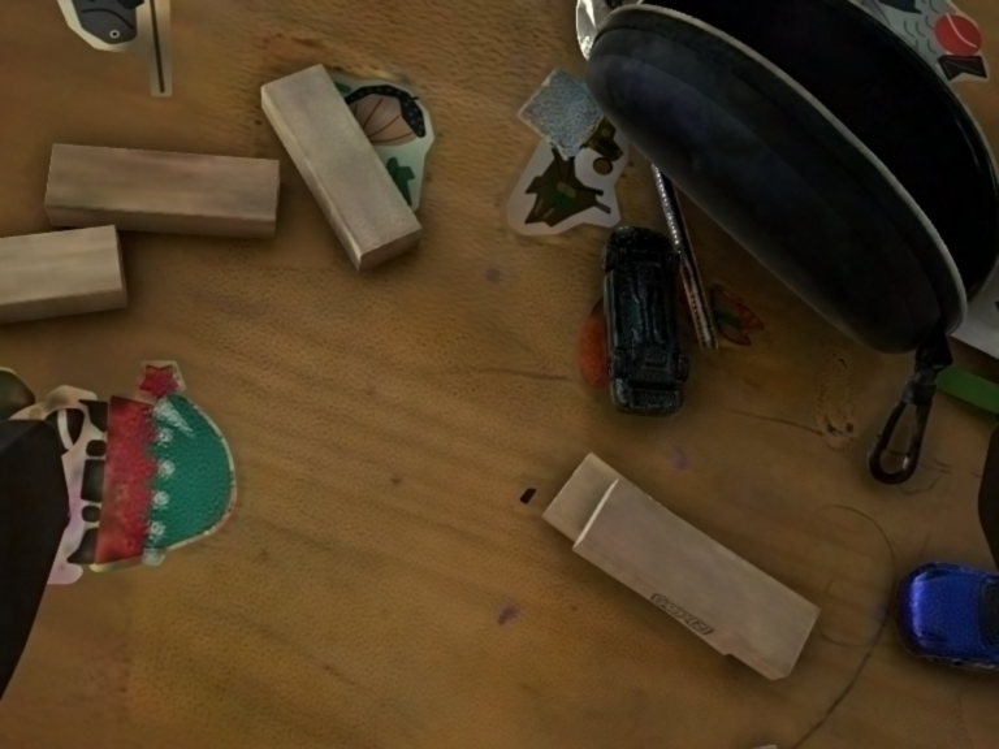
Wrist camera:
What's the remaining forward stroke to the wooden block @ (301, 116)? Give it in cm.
About 31.4 cm, forward only.
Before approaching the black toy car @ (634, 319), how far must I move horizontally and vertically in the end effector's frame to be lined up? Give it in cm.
Aligning the claw with the black toy car @ (634, 319) in the gripper's frame takes 4.4 cm right and 9.7 cm down.
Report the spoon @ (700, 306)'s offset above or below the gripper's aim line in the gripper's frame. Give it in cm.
The TCP, moving up or down in the gripper frame to center on the spoon @ (700, 306), needs to go 10.1 cm down.
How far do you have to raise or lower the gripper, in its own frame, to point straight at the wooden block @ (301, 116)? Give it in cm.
Go 3.7 cm down.
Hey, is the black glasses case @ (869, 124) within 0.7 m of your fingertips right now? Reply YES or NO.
YES
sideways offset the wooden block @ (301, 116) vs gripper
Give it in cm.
Around 7.3 cm left.
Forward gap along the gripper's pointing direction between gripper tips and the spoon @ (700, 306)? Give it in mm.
That'd be 292 mm.
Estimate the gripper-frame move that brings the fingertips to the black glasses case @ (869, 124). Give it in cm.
It's 13.8 cm right, 4.5 cm down and 34.0 cm forward.
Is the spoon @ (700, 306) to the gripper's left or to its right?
The spoon @ (700, 306)? right.
